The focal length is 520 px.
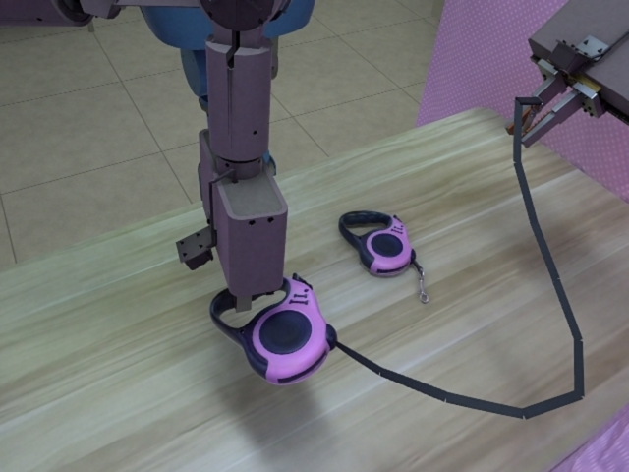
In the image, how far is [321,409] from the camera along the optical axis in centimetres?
62.7

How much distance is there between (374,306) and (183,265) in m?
0.285

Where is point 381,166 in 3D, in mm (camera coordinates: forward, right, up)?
(956, 123, 126)

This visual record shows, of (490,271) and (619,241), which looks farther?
(619,241)

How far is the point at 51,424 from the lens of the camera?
597 millimetres

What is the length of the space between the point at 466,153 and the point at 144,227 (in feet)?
1.967

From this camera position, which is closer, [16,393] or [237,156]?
[237,156]

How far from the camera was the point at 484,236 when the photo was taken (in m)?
0.846

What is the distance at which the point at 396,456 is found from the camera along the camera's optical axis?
59.3 centimetres

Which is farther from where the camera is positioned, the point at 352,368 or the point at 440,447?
the point at 352,368

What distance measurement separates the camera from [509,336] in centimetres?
71.5

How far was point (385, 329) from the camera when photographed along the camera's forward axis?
711 millimetres

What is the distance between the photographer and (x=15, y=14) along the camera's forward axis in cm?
38.9

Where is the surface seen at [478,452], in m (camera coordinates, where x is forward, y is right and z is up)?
(0.602, 0.188, -0.249)

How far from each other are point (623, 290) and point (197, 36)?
733mm

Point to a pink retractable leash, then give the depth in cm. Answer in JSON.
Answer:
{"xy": [290, 349], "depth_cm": 46.0}

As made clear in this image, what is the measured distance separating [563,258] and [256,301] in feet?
1.592

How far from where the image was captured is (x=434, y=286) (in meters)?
0.768
